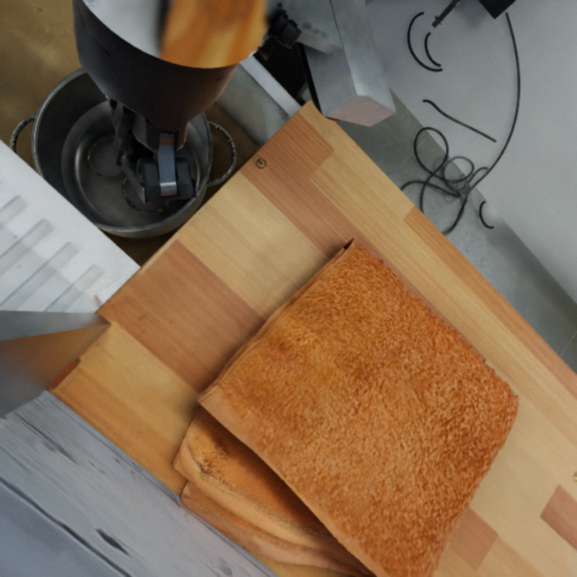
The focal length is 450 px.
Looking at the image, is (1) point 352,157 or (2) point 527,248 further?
(2) point 527,248

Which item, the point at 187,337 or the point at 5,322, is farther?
the point at 187,337

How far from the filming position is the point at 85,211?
0.355m

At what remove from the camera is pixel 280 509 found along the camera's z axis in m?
0.275

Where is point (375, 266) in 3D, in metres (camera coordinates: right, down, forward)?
(0.055, -0.014, 0.285)

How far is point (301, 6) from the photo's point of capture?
200mm

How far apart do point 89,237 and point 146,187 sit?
46 mm

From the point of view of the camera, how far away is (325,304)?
0.275 meters

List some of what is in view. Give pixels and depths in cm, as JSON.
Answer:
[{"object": "orange towel", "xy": [341, 428], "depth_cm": 27.3}]

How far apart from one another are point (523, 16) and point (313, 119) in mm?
1165

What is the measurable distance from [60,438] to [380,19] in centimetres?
110.2

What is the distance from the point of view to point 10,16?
1.137 feet

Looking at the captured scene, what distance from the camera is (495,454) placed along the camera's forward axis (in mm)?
295

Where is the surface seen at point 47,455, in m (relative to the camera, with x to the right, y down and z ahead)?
(-0.094, 0.066, 0.177)

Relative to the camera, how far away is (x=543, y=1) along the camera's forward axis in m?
1.170

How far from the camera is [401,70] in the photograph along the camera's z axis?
1024mm

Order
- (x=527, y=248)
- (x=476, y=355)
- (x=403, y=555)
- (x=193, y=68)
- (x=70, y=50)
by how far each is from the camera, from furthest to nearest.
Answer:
(x=527, y=248) > (x=70, y=50) > (x=476, y=355) > (x=403, y=555) > (x=193, y=68)

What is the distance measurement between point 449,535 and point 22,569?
24.8 centimetres
